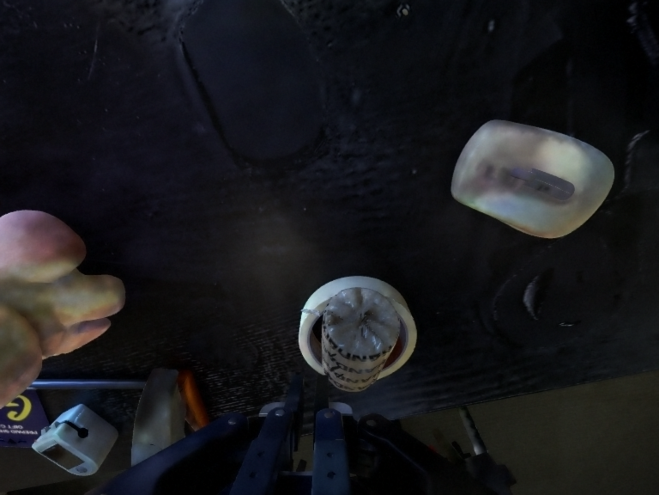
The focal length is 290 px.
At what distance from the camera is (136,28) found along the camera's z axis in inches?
6.67

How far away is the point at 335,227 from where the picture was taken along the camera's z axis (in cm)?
22.0

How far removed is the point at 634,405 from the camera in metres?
1.35

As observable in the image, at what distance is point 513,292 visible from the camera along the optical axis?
0.24m

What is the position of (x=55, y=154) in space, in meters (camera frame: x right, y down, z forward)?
(-0.186, -0.063, 0.198)

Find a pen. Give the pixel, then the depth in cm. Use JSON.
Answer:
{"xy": [100, 382], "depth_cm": 27.4}

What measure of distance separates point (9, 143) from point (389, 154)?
25.6cm

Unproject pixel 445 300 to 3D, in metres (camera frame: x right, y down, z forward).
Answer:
(0.099, 0.045, 0.247)

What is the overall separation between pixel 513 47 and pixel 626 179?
5.00 inches

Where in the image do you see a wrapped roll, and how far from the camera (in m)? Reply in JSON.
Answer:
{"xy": [371, 340], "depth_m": 0.177}

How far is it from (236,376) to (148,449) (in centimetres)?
8.2

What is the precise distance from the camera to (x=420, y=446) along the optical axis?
0.11 m

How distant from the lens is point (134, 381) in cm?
27.5

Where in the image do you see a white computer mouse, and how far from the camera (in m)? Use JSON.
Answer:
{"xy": [579, 176], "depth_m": 0.171}

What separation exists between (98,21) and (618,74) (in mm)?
313

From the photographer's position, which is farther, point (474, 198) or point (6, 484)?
point (6, 484)

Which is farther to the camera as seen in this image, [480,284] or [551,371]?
[551,371]

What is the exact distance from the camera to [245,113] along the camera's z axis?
18.8 centimetres

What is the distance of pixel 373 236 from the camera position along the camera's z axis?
22.3 centimetres

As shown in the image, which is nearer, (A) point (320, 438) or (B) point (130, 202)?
(A) point (320, 438)

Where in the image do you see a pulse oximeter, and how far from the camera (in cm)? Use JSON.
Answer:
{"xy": [79, 424], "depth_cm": 28.2}
